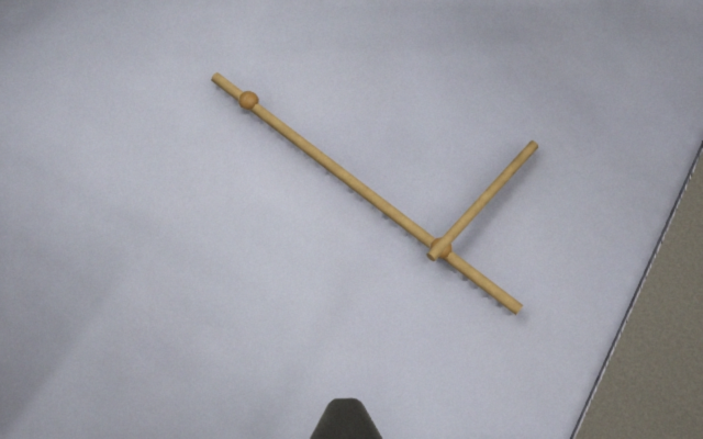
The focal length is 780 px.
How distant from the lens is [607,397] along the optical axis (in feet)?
2.931

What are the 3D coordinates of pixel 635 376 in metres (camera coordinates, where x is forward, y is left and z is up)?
(0.902, -0.330, -0.183)

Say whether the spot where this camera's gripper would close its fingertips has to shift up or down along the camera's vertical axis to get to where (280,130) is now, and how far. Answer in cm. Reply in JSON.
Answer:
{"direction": "up", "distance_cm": 5.4}

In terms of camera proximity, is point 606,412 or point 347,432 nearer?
point 347,432

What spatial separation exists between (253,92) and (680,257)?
2.904 feet

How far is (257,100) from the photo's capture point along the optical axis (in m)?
0.193

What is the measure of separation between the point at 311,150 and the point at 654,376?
0.825 metres

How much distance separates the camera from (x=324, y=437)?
0.321ft

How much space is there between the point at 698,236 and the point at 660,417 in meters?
0.238

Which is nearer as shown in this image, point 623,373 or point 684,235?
point 623,373

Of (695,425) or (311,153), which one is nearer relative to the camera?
(311,153)

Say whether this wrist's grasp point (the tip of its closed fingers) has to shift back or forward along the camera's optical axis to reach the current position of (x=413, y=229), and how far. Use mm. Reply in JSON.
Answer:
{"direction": "forward", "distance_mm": 60}

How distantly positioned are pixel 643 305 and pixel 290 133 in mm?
843

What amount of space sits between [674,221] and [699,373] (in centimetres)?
19.4

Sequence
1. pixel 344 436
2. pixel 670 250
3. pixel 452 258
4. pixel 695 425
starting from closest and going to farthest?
pixel 344 436
pixel 452 258
pixel 695 425
pixel 670 250

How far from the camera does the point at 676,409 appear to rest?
2.905 feet

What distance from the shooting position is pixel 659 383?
35.37 inches

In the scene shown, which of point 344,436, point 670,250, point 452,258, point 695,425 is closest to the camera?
point 344,436

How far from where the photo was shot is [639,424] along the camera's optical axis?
2.888 ft

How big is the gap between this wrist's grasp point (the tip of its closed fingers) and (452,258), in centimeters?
6.6

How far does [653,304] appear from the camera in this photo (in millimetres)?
938

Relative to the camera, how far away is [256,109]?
192 mm

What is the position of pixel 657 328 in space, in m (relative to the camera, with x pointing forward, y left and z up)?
(0.925, -0.364, -0.130)

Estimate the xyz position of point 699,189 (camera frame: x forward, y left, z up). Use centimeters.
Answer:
(99.9, -44.7, 3.9)

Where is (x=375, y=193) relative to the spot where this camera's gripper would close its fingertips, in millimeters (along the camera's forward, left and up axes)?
(64, -6, 38)

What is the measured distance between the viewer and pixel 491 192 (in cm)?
18.0

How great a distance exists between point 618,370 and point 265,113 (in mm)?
814
